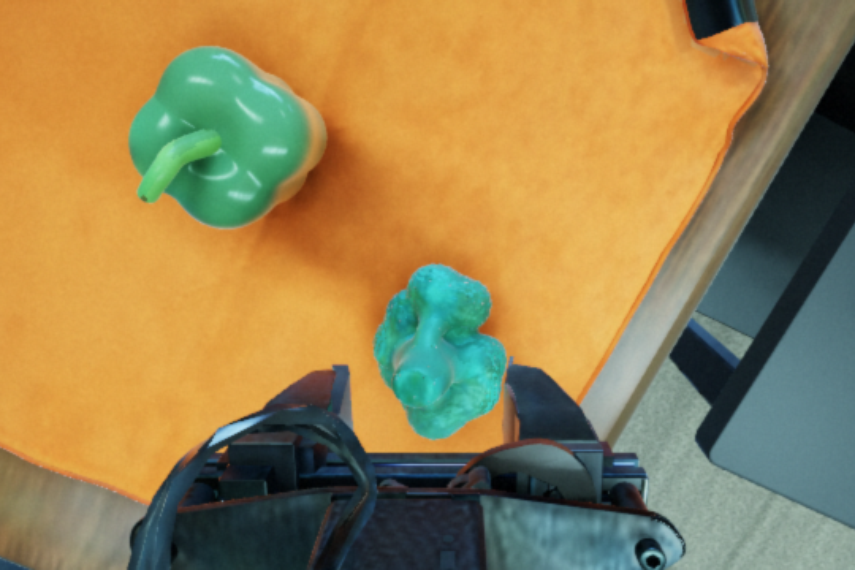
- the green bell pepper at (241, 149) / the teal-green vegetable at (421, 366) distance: 8 cm
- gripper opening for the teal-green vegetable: 4 cm
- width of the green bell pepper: 5 cm
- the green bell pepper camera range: 17 cm
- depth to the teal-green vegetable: 19 cm
